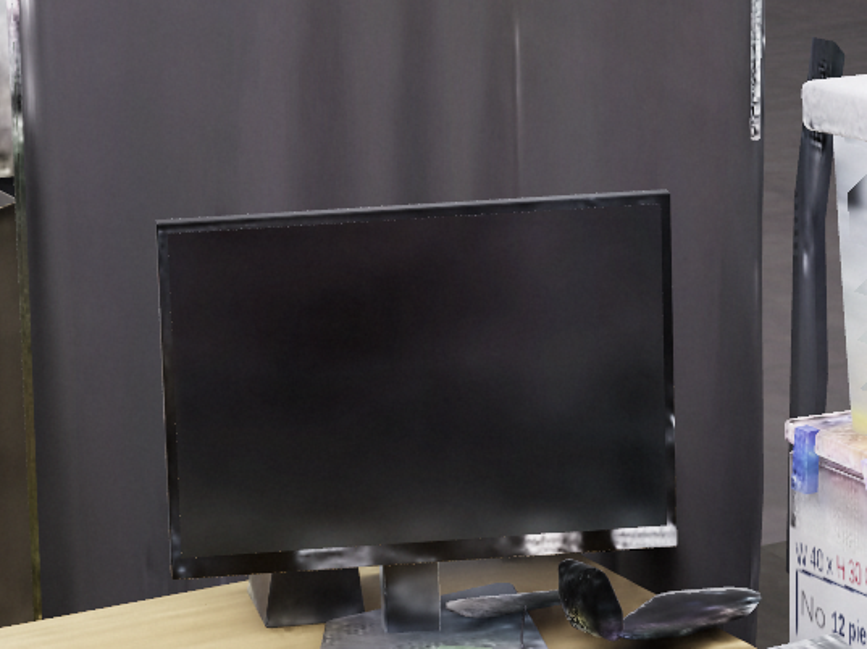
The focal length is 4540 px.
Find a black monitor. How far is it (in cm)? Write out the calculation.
Position in the image: (477, 388)
Opposite edges: (164, 445), (674, 414)
Size in pixels = √((674 − 164)² + (445 − 414)²) = 511 px
Actual size ≈ 49.8 cm
Distance from the camera = focal length × actual size ÷ size in pixels = 4540 × 49.8 ÷ 511 = 442.5 cm
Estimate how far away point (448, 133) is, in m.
5.143
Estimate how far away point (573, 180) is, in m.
4.894
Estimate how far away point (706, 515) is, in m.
4.734
